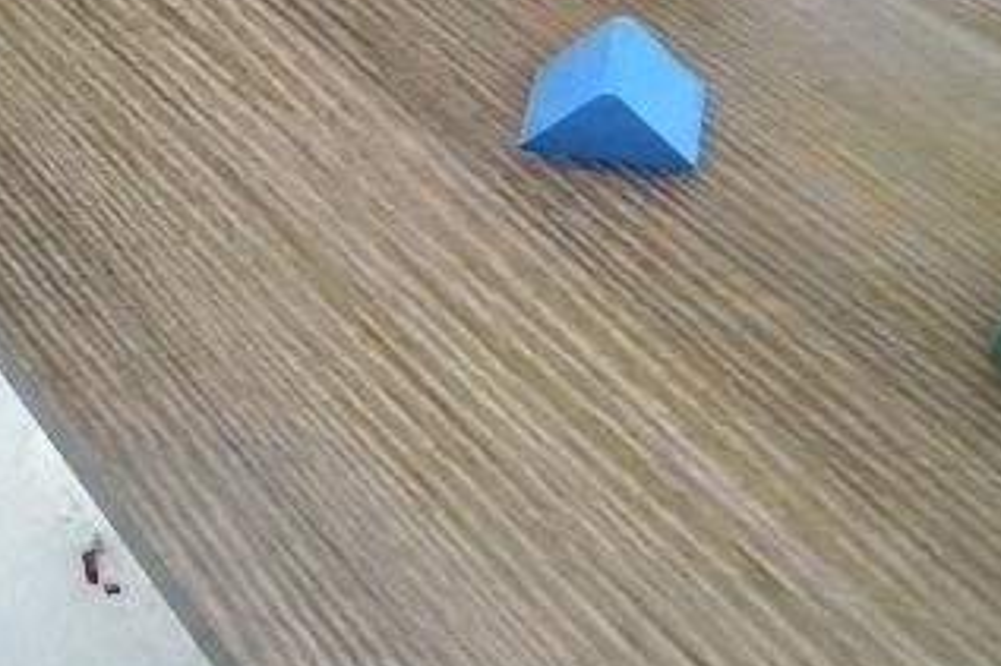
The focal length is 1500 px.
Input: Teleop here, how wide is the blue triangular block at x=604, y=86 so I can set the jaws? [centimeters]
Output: 4.0 cm.
